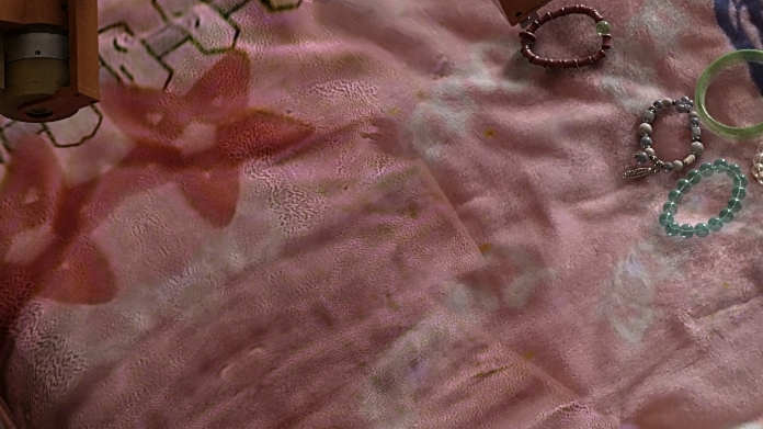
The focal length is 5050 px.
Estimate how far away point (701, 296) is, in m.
3.688
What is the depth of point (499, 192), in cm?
377.8
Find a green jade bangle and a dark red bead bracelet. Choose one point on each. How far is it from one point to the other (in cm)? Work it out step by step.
Green jade bangle: pixel (699, 92), depth ≈ 379.6 cm
Dark red bead bracelet: pixel (535, 60), depth ≈ 384.0 cm
Difference across the image ≈ 12.7 cm
Depth difference = 384.0 - 379.6 = 4.4 cm
Straight-line distance = √(difference across the image² + depth difference²) = √(12.7² + 4.4²) = 13.4 cm
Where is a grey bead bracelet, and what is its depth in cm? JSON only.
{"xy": [683, 108], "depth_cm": 380.1}
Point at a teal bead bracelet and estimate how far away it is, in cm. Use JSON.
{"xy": [733, 175], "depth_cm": 375.6}
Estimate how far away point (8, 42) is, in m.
3.670
